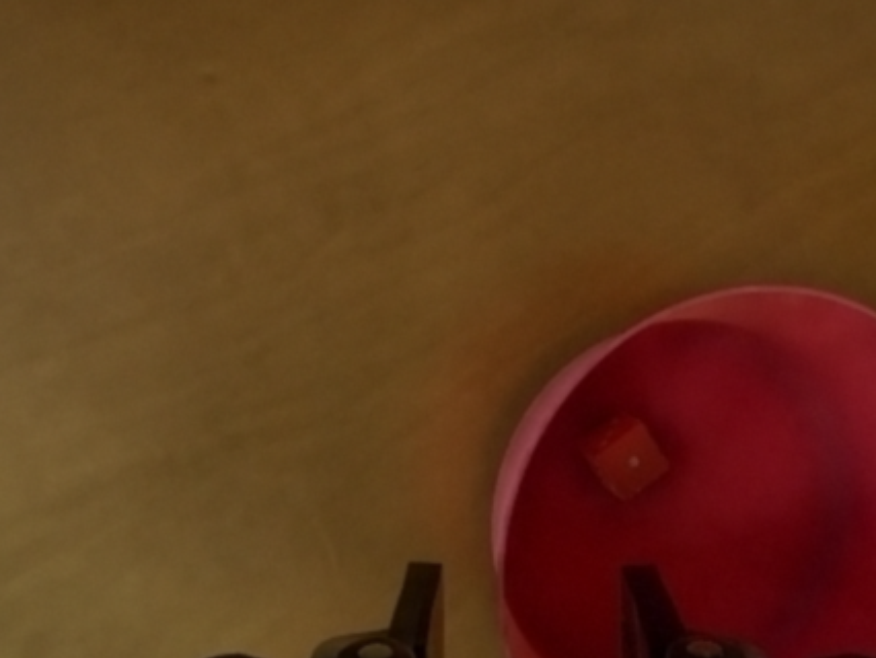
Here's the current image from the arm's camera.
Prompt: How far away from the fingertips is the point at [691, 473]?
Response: about 8.3 centimeters

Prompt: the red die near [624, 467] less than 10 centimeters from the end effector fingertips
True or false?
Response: true

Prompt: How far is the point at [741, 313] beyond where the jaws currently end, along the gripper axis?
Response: about 5.1 centimeters

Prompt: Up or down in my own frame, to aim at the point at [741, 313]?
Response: up

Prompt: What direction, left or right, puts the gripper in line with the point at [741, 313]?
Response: right

